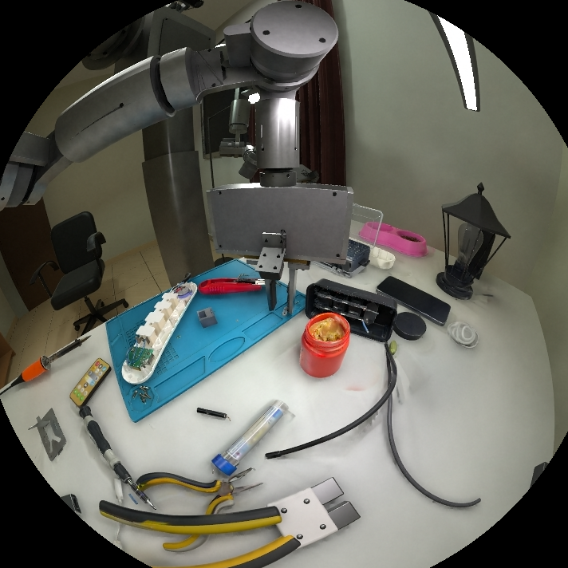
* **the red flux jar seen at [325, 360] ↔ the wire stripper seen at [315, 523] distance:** 16.2 cm.
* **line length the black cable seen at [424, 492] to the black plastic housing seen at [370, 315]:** 24.2 cm.
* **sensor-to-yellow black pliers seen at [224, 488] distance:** 12.2 cm.
